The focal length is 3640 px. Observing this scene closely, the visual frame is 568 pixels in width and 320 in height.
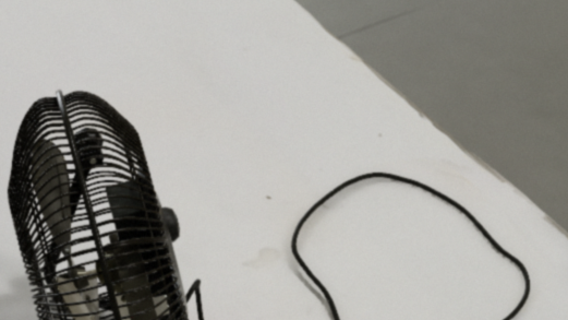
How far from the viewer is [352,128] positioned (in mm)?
3478

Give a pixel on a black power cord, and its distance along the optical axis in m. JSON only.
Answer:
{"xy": [460, 208], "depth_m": 3.382}

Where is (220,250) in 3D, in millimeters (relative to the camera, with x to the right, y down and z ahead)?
(-58, 82, 3322)

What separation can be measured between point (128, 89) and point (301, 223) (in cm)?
27.2

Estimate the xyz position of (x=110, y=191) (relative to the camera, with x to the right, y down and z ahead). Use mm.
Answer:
(-144, 26, 3032)

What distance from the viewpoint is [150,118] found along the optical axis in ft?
11.398

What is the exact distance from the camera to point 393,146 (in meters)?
3.458

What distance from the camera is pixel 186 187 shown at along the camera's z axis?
3.393 meters

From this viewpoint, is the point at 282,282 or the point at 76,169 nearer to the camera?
the point at 76,169

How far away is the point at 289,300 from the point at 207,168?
8.00 inches

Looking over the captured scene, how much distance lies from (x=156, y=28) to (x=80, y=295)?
0.619 meters

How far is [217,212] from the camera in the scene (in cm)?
336.6

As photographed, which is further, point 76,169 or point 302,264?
point 302,264

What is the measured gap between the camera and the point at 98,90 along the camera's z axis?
3506 mm

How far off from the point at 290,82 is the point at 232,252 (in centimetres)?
27.0

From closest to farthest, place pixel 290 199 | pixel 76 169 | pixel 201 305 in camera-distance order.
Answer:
pixel 76 169, pixel 201 305, pixel 290 199

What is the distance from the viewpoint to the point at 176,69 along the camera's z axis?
11.610 ft

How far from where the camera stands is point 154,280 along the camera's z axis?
3.023m
